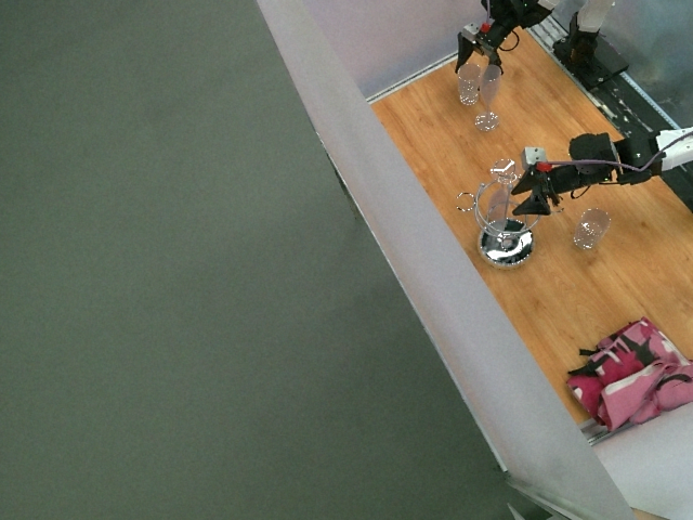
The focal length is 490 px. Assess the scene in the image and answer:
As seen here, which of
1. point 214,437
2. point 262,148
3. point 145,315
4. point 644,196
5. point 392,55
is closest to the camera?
point 644,196

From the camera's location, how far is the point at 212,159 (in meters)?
2.64

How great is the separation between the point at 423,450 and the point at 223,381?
90.6cm

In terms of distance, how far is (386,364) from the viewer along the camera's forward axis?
205.5 centimetres

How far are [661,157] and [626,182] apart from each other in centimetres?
7.4

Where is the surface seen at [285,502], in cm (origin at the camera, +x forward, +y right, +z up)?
(194.5, -24.1, -95.3)

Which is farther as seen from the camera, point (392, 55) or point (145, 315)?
point (145, 315)

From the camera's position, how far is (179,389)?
2.21 m

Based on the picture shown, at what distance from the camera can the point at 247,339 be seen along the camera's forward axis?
2.23 meters

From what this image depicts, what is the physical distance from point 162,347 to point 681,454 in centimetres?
216.3

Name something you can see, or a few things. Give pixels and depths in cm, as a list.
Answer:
- pink folded camouflage cloth (610, 394): 108.2 cm
- silver wine glass rack (497, 249): 132.1 cm
- clear wine glass (470, 98): 152.5 cm
- clear champagne flute (487, 72): 133.5 cm

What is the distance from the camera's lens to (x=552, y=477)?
564mm

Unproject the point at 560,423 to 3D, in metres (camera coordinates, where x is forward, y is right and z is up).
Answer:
(0.382, 0.166, -0.126)

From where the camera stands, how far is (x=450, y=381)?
6.481 ft

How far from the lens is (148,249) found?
2520 millimetres

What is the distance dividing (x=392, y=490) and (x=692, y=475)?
1621 millimetres

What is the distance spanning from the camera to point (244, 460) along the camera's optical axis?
2.04 m

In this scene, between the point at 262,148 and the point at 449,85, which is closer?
the point at 449,85
